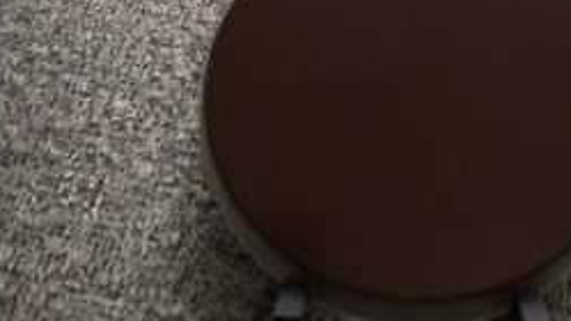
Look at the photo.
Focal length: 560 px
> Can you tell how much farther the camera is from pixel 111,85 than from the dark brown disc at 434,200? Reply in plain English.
Behind the dark brown disc at 434,200, at a greater camera distance, sits pixel 111,85, by 5.4 cm.
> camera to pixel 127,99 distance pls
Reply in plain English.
The camera's distance to pixel 127,99 comes out to 22.0 cm.
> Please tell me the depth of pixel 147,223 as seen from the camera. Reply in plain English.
The depth of pixel 147,223 is 20.5 cm.
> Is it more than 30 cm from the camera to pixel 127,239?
No.
